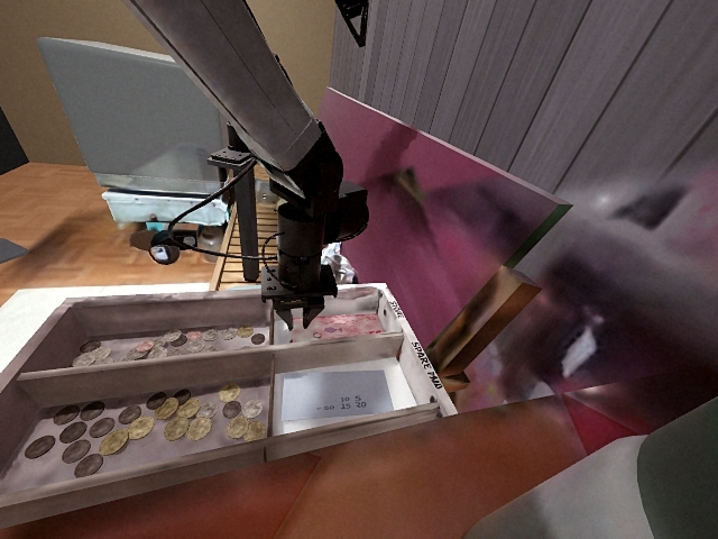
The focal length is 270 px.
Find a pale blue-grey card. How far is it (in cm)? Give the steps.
Pixel: (355, 392)
Opposite edges: (282, 397), (389, 389)
Size in pixels = sqrt((389 - 282)^2 + (397 - 389)^2) = 107 px
Actual size: about 14.7 cm
Distance from the camera = focal length * actual size / size in pixels = 270 * 14.7 / 107 = 37.1 cm
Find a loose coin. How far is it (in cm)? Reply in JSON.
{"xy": [171, 434], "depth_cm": 29.7}
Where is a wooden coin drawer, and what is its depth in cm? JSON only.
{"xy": [44, 372], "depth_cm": 28.0}
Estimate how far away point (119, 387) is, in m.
0.313
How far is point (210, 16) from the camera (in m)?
0.155
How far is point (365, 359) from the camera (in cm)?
41.9
